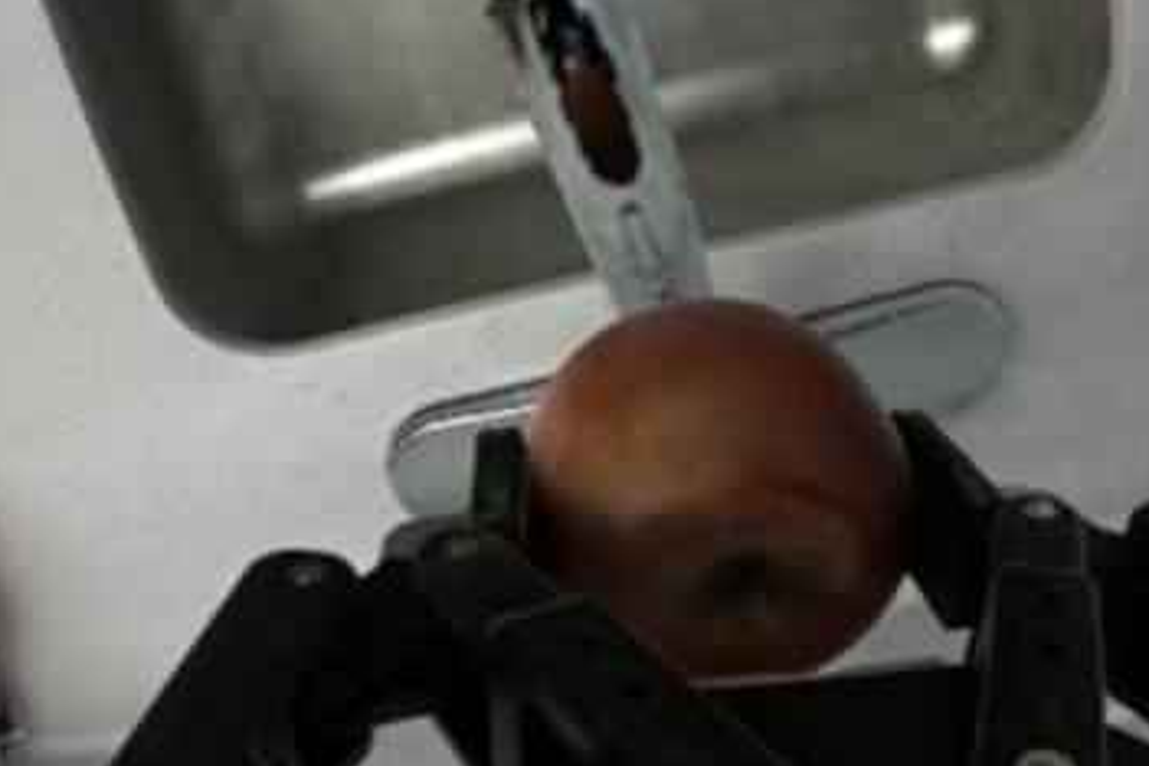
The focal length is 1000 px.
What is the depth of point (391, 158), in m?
0.49
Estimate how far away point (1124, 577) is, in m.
0.11
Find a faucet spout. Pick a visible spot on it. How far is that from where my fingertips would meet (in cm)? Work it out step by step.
Where the fingertips would meet: pixel (699, 457), depth ≈ 16.9 cm
Faucet spout: pixel (620, 158), depth ≈ 18.8 cm
Ahead = object depth - fingertip depth = 18.8 - 16.9 = 1.9 cm
Right of the fingertips ≈ -1.2 cm
Down from the fingertips ≈ -5.4 cm
Total distance = √(ahead² + right² + down²) = √(1.9² + (-1.2)² + (-5.4)²) = 5.8 cm
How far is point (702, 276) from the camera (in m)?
0.23
